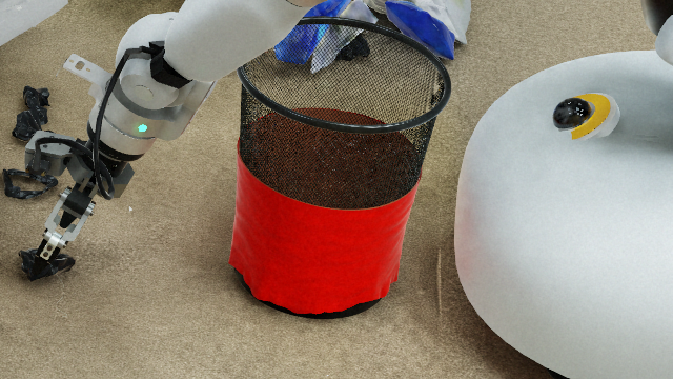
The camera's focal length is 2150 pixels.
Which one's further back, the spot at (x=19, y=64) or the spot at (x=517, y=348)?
spot at (x=19, y=64)

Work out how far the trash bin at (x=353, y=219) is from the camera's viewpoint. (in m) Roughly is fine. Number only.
2.3

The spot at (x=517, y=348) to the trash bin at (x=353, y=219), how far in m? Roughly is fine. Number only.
0.2

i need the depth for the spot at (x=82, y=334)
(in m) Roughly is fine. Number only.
2.3

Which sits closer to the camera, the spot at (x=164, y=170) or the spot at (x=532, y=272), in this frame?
spot at (x=532, y=272)

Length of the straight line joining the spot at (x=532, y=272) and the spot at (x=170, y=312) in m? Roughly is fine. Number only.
0.4

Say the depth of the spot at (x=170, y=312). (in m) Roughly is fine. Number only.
2.4

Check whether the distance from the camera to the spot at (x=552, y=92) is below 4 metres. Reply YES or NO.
YES.

